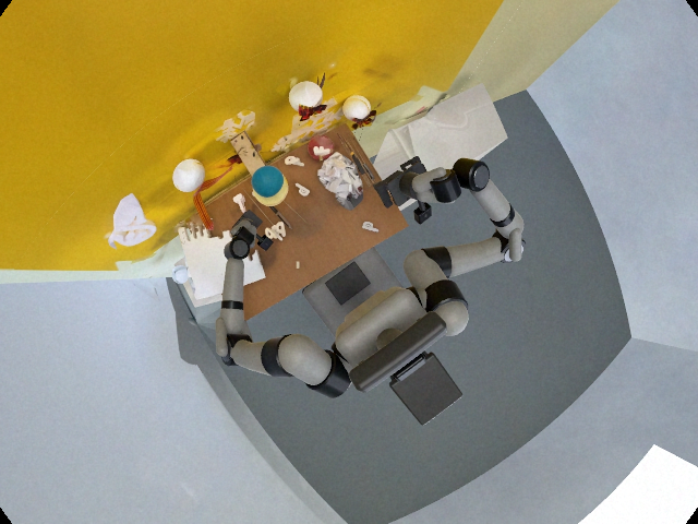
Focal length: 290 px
Question: What is the distance between the camera and the point at [335, 295]? (Unit: cm) Tell me briefly.
Answer: About 155.5 cm from the camera.

Question: Checking: how far is the white foam ball at [357, 108] from my camera right now? (Unit: cm) Answer in a sentence.
Answer: That's 92.0 cm.

Question: Next, the distance between the point at [350, 285] and the red round container at [325, 140]. (Unit: cm) Tell me briefly.
Answer: About 78.0 cm apart.

Question: Does the point at [350, 285] or the red round container at [325, 140] sit farther from the camera? Answer in a sentence.
Answer: The point at [350, 285] lies farther out.

